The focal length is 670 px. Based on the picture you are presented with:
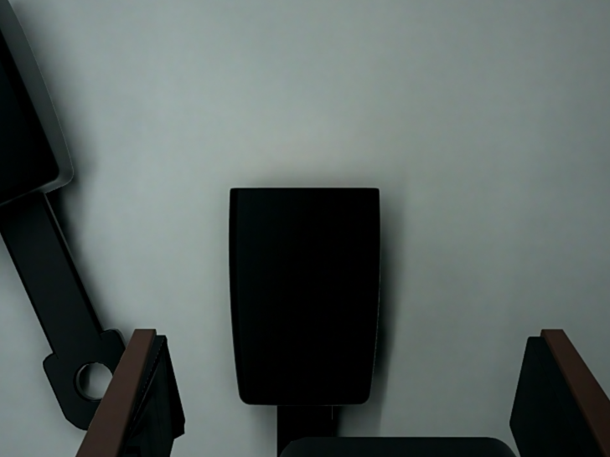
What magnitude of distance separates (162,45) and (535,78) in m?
0.14

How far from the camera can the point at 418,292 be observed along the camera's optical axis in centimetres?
24.5

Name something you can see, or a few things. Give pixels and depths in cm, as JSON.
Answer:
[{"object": "black seat belt buckle", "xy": [297, 286], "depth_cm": 21.4}]

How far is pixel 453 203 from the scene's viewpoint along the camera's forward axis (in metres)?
0.25

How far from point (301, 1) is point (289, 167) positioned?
2.46 inches

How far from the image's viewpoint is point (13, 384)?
0.801ft

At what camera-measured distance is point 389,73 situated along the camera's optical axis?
0.25m

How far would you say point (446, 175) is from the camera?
24.7 centimetres

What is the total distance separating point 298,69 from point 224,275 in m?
0.08

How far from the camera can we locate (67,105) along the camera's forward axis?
248 mm

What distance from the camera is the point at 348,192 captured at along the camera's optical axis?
8.41 inches

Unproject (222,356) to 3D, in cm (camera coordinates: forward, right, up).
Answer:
(24.5, -3.0, -4.7)

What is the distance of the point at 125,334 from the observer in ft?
0.80

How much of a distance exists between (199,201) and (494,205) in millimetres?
109

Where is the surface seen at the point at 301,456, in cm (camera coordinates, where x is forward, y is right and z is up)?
(6.3, 0.0, -2.1)
